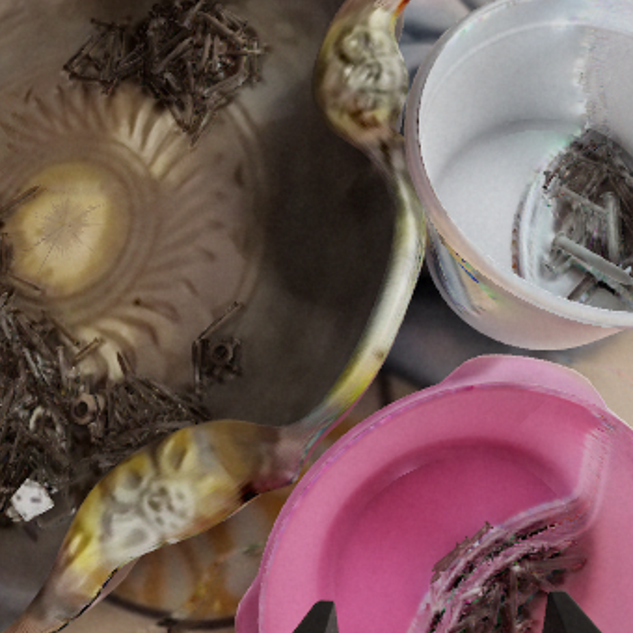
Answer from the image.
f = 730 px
**Question:** What is the Euclidean distance between the white plastic cup @ (499, 123) and the surface at (397, 148)? Use centimetres.
**Answer:** 9.2 centimeters.

**Question:** Find the distance between the surface at (445, 624) and the camera. Use centimetres.
**Answer:** 23.4 centimeters.

**Question:** Given the surface at (401, 535) and the surface at (397, 148), return the one closer to the camera.
**Answer:** The surface at (397, 148).

**Question:** Between the surface at (484, 259) and the white plastic cup @ (499, 123), what's closest to the camera?
**Answer:** The surface at (484, 259).

